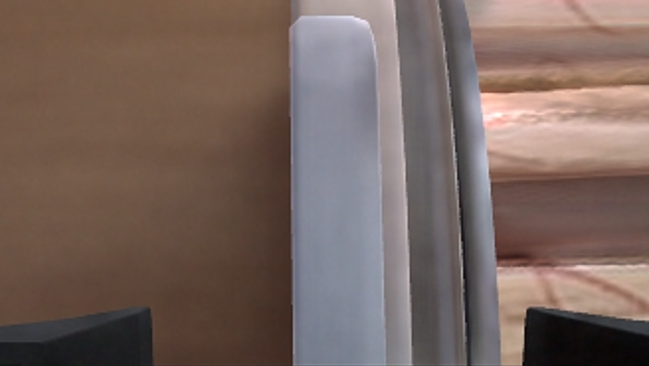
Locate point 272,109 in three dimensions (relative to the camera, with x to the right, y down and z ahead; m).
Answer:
(-0.010, -0.014, 0.277)

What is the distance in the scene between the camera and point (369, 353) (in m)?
0.23

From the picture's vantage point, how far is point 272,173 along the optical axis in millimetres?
270

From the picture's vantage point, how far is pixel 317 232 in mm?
232

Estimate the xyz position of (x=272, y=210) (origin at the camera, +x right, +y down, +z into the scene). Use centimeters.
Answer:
(-1.0, 0.5, 26.7)

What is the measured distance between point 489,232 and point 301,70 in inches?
2.52

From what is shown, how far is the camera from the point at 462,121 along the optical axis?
29.8 cm

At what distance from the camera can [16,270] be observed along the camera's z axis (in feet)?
0.86

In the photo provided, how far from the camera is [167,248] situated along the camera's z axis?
0.26 meters

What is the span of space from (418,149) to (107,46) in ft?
0.21

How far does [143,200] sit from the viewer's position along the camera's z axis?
0.27 meters

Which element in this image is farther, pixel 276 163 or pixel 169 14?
pixel 169 14

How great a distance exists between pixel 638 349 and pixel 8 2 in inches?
7.04

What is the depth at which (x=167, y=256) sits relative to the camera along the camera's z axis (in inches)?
10.36

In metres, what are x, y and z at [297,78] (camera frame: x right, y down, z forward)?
(-0.004, -0.017, 0.240)

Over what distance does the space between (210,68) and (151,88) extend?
1.2 centimetres

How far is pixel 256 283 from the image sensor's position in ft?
0.86

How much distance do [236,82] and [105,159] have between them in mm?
30

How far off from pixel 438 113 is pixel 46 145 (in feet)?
0.26
